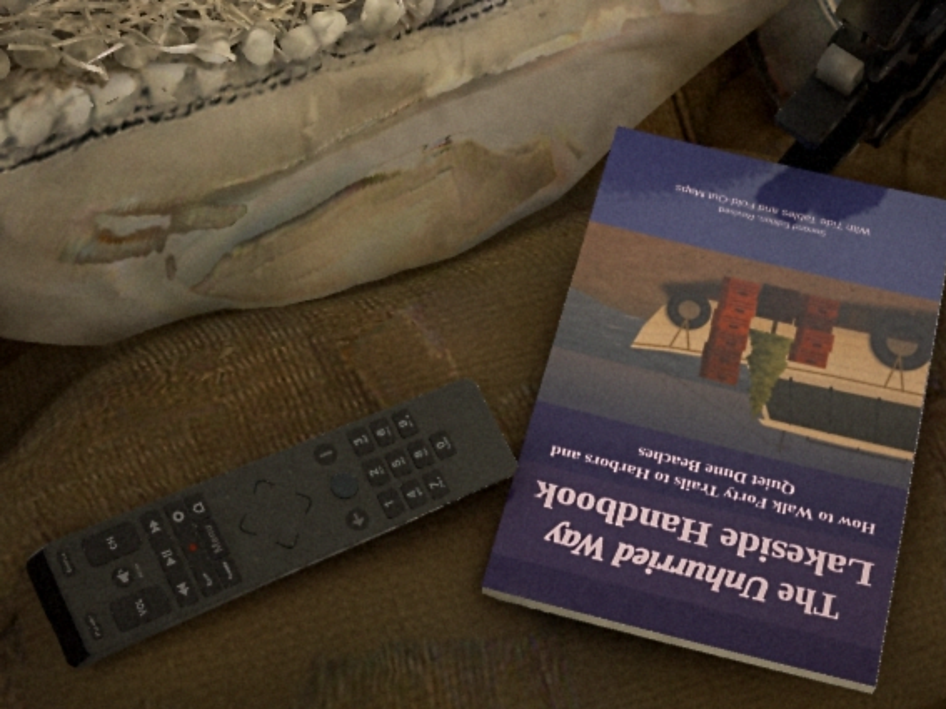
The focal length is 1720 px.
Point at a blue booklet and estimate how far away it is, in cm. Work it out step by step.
Pixel: (769, 414)
Edges: (547, 365), (915, 448)
Size in the image = sqrt((915 - 547)^2 + (448 - 365)^2) = 377 px
Real size ≈ 15.2 cm
Depth = focal length * real size / size in the image = 1720 * 15.2 / 377 = 69.3 cm
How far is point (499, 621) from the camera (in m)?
0.66
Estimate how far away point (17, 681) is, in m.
0.61
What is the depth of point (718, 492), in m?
0.68
